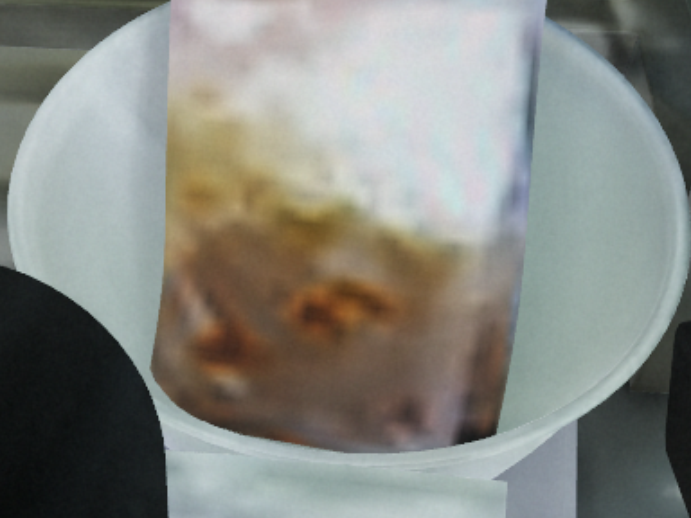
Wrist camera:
depth at the spot at (614, 150) ... 190 mm
Euclidean distance the filled sauce sachet seen at (346, 74) to the spot at (353, 182) ... 19 mm
range the spot at (664, 141) to the spot at (614, 150) ... 12 mm
